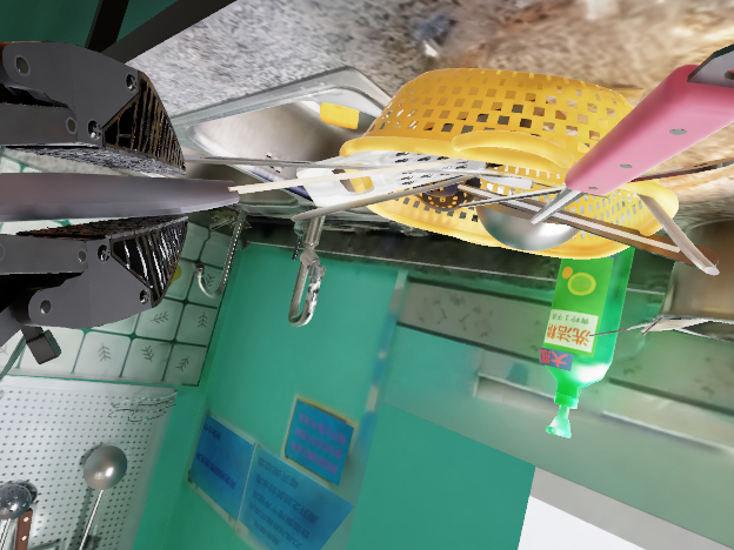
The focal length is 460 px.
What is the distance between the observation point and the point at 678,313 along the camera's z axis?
48.3cm

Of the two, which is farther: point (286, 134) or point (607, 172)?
point (286, 134)

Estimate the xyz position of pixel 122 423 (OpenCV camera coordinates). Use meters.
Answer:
(-0.605, 0.369, 1.140)

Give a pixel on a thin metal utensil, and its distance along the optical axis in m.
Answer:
[664,215], 0.244 m

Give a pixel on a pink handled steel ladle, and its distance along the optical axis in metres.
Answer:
[685,96], 0.123 metres

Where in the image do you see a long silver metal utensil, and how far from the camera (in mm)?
(201, 159), 272 mm

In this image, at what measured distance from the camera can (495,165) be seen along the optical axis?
0.41 metres

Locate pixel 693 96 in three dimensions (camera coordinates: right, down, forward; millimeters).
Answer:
(86, -47, 122)

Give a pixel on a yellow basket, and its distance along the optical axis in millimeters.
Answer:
(552, 152), 245 millimeters

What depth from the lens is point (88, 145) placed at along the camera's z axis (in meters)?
0.12

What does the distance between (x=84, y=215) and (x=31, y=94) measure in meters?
0.07

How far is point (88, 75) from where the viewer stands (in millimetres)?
117

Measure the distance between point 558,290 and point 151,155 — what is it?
1.954 ft

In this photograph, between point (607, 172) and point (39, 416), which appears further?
point (39, 416)

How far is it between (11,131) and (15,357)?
108.0cm

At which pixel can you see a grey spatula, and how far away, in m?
[128, 190], 0.170 m

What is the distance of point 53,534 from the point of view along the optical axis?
1058 millimetres

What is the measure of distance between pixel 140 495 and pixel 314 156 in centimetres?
98.9

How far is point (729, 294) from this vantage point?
447 millimetres

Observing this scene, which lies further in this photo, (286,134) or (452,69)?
(286,134)

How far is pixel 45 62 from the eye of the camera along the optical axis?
4.02 inches

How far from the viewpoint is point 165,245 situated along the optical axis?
16.1cm
